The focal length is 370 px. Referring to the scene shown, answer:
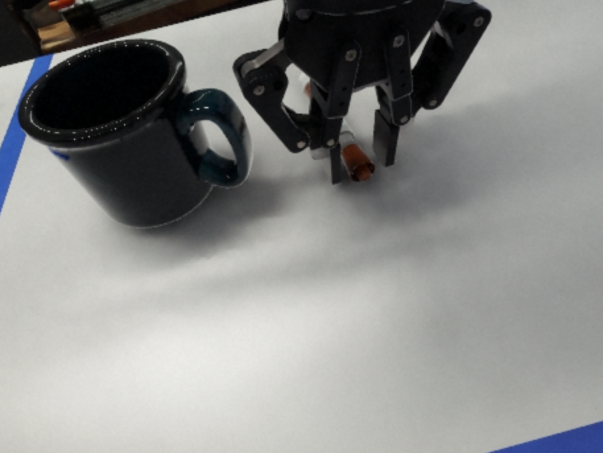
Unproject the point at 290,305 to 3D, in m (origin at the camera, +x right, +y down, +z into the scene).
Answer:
(-0.007, 0.047, 0.225)

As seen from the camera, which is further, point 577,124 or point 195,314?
point 577,124

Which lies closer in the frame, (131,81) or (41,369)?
(41,369)

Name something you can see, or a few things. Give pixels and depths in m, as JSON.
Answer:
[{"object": "dark mug", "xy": [122, 159], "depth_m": 0.210}]

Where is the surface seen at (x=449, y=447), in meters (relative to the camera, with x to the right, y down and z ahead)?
(0.068, 0.102, 0.179)

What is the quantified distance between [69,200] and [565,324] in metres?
0.35

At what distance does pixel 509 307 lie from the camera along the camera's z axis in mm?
213

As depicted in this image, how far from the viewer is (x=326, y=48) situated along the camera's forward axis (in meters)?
0.18

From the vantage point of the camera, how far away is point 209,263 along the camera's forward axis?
0.25 metres

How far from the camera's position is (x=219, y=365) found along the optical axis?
20.9 cm

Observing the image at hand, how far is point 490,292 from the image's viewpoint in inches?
8.60

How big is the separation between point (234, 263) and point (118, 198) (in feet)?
0.28

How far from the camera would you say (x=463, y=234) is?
242 mm

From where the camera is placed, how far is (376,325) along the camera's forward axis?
8.41 inches

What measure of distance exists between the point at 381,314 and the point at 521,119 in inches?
7.85

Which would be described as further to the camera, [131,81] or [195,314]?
[131,81]

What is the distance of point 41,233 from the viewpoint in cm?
27.8

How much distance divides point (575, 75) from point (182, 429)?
15.41 inches
